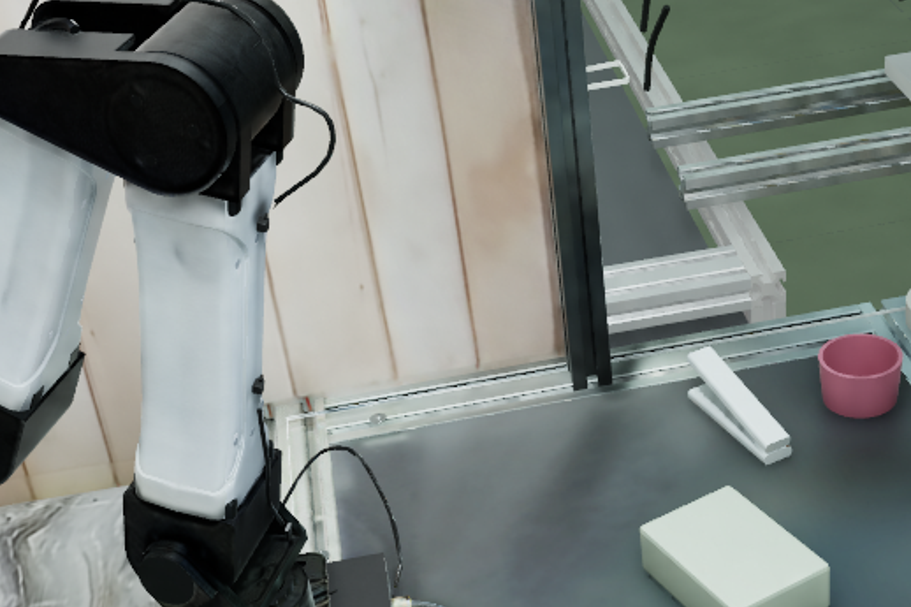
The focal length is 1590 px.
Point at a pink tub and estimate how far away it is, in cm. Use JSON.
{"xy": [848, 368], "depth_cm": 114.3}
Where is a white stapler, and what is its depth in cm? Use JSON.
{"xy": [739, 405], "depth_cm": 109.0}
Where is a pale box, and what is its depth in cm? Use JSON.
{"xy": [728, 549], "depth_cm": 95.2}
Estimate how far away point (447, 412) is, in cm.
118.0
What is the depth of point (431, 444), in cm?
113.9
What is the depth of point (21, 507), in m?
1.132
